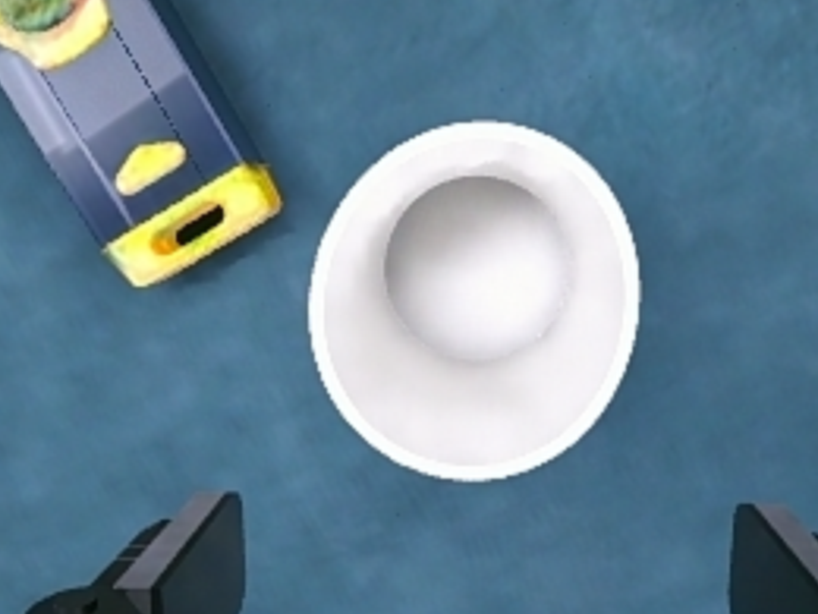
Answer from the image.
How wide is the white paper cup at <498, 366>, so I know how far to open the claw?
6.8 cm

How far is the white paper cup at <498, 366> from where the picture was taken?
23.9 cm

